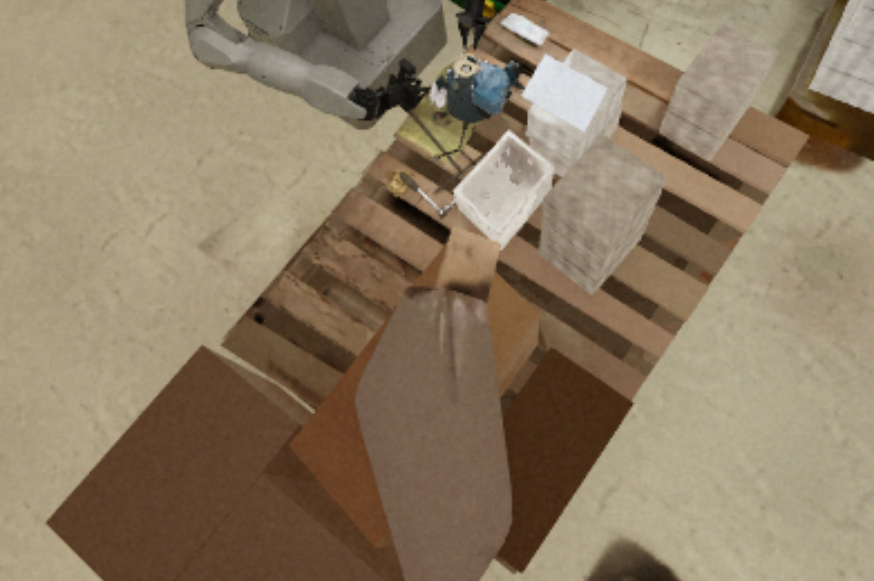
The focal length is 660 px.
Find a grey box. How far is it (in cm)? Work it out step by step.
Pixel: (720, 99)
Edges: (684, 72), (748, 109)
Apparent span = √((748 - 684)² + (109 - 72)²) = 74 px
Real span ≈ 20.3 cm
Distance = focal length · real span / apparent span = 660 · 20.3 / 74 = 181.1 cm
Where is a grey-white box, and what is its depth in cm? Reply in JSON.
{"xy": [548, 132], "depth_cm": 176.8}
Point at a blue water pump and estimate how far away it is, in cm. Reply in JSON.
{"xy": [472, 92], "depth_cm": 185.6}
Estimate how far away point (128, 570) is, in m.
1.425
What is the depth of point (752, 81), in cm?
173.5
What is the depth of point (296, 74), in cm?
172.7
